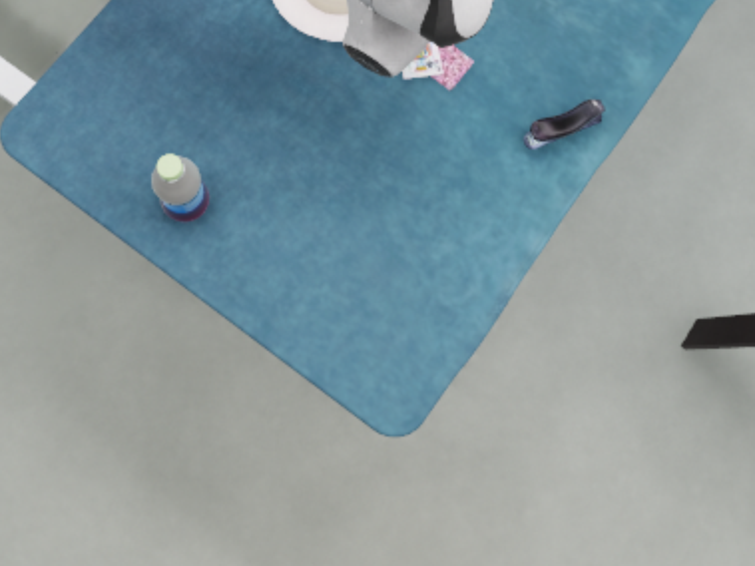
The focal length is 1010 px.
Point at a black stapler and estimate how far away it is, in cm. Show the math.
Pixel: (562, 124)
Edge pixels: (524, 139), (603, 107)
Apparent size = sqrt((603 - 524)**2 + (139 - 107)**2) = 85 px
Real size ~ 11.5 cm
Depth = focal length * real size / apparent size = 1010 * 11.5 / 85 = 136.6 cm
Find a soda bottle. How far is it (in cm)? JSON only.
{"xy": [194, 194], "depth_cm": 125.8}
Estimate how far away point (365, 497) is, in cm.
194.9
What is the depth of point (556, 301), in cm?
206.7
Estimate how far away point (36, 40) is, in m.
2.190
